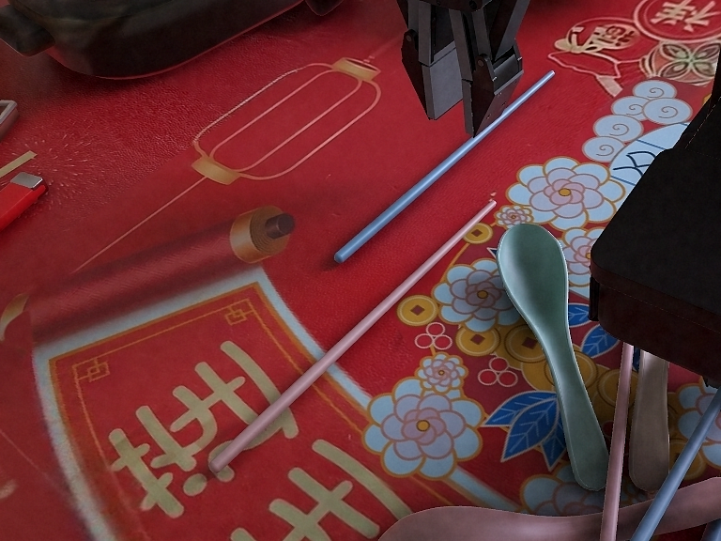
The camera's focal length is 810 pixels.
Question: Quick one: the red lighter near (23, 199) nearer the lens than the green spoon near (543, 269)?
Answer: no

Question: Tell me if the pink chopstick near (294, 389) is beyond 20 cm from the camera.
Answer: yes

Question: which is deeper the point at (650, 490) or the point at (574, 197)
Answer: point at (574, 197)

Question: From the camera, how far is the blue chopstick near (679, 472) (centimetres)? Just the number.
Answer: 33.1

Question: the depth at the beige spoon near (653, 416) (centimetres)? Just the number.
Answer: 35.5

Question: Need depth of the point at (407, 175) from the camera. Measure in centimetres. Just the number.
Answer: 51.9

